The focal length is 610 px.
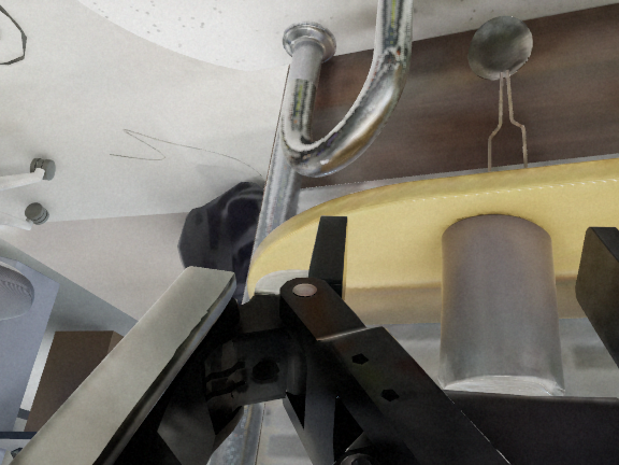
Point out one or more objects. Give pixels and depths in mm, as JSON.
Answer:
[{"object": "faucet", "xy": [380, 93], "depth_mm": 286}, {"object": "hanging utensil", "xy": [506, 41], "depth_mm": 374}, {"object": "grey cylinder", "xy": [503, 282], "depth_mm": 212}]

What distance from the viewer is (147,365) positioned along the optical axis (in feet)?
0.299

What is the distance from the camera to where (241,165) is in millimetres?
1734

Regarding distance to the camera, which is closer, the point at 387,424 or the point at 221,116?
the point at 387,424

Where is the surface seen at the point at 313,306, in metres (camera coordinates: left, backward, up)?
(-0.001, -0.113, -0.014)

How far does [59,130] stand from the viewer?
169.1cm

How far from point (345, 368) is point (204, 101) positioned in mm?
1471

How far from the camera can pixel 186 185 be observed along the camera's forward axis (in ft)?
6.153

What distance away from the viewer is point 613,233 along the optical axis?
147 mm

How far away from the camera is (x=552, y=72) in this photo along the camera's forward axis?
1.387ft

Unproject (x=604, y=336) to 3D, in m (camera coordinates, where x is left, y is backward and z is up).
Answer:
(-0.070, -0.141, -0.025)

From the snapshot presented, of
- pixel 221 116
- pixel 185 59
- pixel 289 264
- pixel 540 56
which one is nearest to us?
pixel 289 264

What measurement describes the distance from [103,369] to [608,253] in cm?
11.2

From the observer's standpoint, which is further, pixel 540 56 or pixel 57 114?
pixel 57 114

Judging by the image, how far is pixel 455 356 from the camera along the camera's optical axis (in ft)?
0.694

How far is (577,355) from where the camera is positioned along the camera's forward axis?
306mm

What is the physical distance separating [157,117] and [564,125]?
1.326 m

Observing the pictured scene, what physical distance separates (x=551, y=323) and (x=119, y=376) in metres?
0.167
